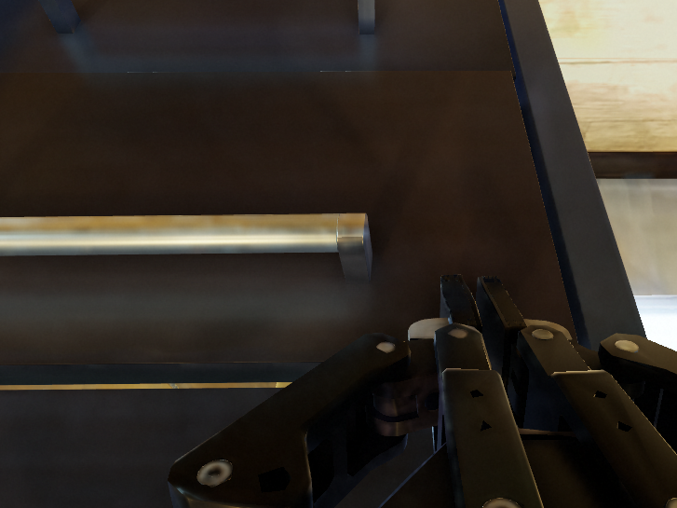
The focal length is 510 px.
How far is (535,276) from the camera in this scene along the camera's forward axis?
18.2cm

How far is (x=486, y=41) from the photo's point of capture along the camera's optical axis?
0.868ft

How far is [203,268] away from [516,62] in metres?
0.19

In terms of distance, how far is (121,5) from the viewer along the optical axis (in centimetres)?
30.0

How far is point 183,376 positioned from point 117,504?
1.68 inches

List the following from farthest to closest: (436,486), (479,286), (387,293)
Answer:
(387,293), (479,286), (436,486)

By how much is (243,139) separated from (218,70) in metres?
0.05

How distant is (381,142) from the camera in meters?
0.23

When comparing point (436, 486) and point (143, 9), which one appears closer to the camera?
point (436, 486)

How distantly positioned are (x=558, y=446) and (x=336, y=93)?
7.69 inches

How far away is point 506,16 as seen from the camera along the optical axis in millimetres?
278

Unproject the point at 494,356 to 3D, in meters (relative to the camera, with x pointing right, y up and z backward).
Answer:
(0.044, -0.029, -0.142)

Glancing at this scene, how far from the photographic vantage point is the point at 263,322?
0.594 feet

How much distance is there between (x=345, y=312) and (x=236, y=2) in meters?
0.21

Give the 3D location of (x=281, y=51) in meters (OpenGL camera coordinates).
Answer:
(-0.029, 0.106, -0.268)

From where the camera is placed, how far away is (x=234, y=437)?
9.3 cm

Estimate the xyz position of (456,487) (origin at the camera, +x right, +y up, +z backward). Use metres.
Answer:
(0.018, -0.034, -0.075)

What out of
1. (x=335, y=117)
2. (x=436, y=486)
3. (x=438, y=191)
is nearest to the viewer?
(x=436, y=486)

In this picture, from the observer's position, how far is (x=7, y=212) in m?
0.22

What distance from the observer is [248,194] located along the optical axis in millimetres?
214

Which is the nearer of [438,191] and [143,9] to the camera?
[438,191]

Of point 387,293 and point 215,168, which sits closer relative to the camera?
point 387,293

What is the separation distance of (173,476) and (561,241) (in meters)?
0.16
